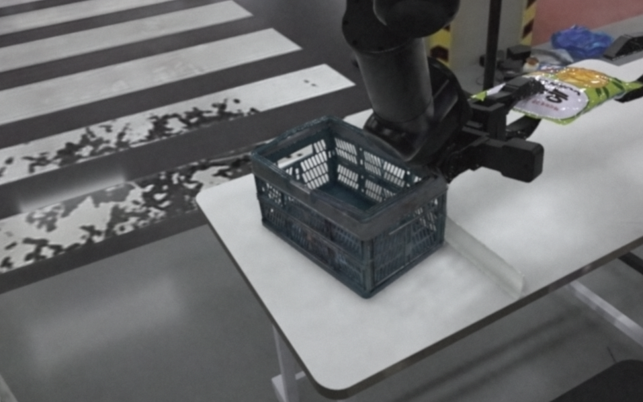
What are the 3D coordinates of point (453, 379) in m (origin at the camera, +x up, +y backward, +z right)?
(-0.521, -1.713, 0.387)

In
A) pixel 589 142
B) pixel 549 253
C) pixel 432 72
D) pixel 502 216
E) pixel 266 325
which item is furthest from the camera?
pixel 266 325

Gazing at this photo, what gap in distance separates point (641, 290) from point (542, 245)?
3.806 ft

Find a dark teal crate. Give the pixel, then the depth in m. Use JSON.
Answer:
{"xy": [331, 232], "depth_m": 0.954}

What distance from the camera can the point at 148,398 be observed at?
1.733 metres

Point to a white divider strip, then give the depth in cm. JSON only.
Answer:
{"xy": [463, 239], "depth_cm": 102.3}

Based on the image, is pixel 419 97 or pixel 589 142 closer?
pixel 419 97

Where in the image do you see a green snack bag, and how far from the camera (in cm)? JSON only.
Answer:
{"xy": [568, 96], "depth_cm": 91.0}

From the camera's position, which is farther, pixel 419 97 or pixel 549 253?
pixel 549 253

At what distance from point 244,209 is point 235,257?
14.9 cm

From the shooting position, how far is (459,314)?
91.4 cm

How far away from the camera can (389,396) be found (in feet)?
5.510

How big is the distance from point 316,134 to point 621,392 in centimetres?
87.8

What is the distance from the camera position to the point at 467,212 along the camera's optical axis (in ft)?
3.695

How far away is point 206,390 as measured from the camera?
5.722 ft

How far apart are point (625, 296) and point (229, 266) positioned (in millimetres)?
1375

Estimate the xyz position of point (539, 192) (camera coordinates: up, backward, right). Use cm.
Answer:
(1.7, -116.0, 43.3)

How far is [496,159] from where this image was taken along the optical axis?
2.625ft

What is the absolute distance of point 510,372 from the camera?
171.8 cm

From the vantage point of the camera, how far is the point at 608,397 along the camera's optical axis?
4.198 feet
